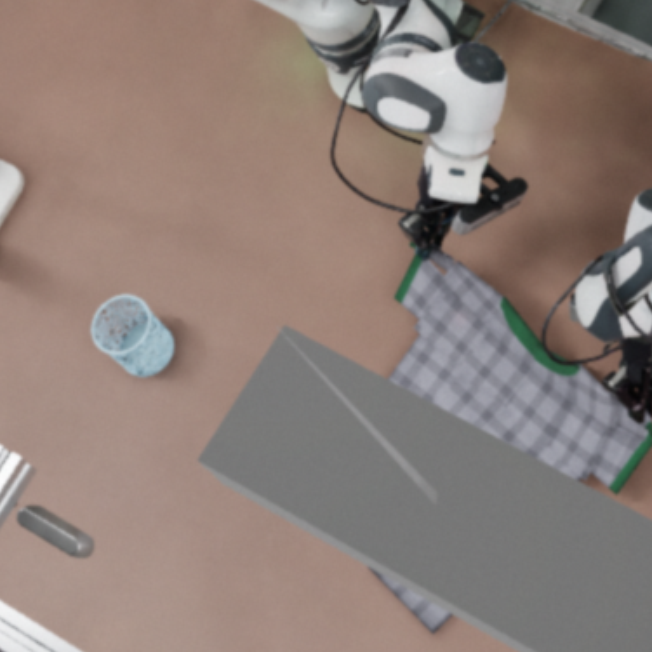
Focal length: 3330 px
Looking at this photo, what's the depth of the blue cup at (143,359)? 4.70 m.
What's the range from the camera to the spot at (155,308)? 4.72 m.
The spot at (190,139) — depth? 4.81 m.
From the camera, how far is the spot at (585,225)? 4.54 m.
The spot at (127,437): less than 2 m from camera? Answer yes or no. No.
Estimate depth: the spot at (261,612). 4.49 m.
